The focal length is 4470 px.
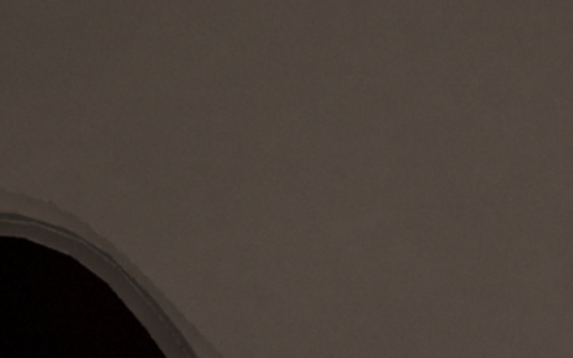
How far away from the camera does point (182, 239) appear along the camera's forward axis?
59.8cm

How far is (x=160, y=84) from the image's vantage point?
1.988 feet

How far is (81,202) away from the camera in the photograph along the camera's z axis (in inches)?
23.69

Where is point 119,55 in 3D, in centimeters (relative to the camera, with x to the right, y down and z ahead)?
(-2.3, -1.7, 60.8)

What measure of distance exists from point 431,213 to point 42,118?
5.5 centimetres

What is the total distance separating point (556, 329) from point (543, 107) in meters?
0.03

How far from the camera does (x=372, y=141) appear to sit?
60.0cm

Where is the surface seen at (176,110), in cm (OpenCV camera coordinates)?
(-1.5, -0.9, 60.4)

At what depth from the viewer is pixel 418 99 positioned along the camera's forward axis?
23.66 inches

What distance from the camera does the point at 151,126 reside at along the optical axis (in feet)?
1.98

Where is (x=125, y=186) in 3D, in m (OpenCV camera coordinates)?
(-0.022, 0.001, 0.602)

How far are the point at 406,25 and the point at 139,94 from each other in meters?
0.04

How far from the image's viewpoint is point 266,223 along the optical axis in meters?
0.60

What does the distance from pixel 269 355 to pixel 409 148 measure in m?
0.03

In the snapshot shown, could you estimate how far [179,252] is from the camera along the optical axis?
0.60 m

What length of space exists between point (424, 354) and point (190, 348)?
3.6 cm

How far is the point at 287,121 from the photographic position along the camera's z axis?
0.60m

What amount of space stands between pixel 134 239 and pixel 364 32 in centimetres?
4.2
